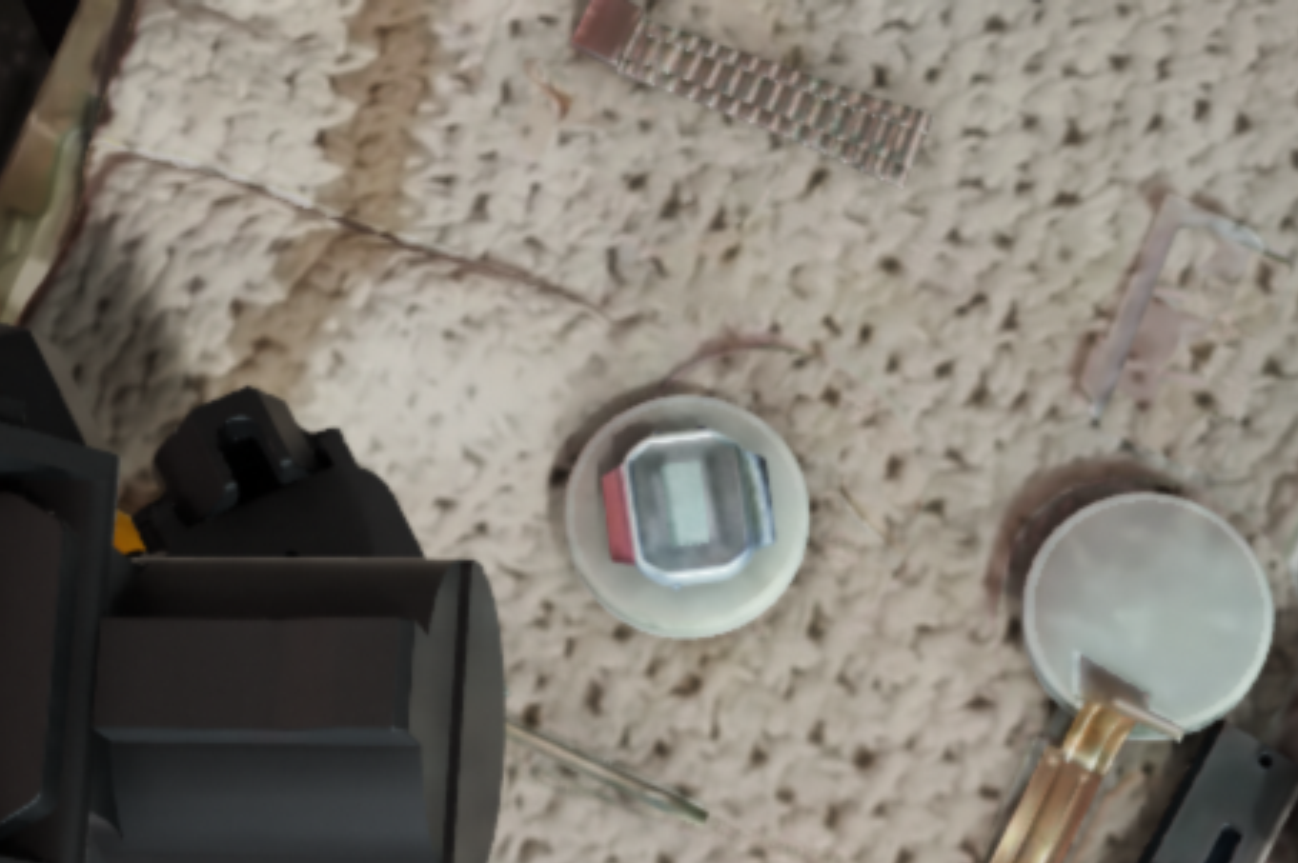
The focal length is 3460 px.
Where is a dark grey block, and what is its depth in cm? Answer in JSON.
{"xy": [1216, 804], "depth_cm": 77.5}
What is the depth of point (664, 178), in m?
0.82
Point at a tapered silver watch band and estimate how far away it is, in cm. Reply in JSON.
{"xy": [644, 58], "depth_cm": 82.8}
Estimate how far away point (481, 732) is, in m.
0.60
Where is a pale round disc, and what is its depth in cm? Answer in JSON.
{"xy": [739, 595], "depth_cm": 79.1}
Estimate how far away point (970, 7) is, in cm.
83.2
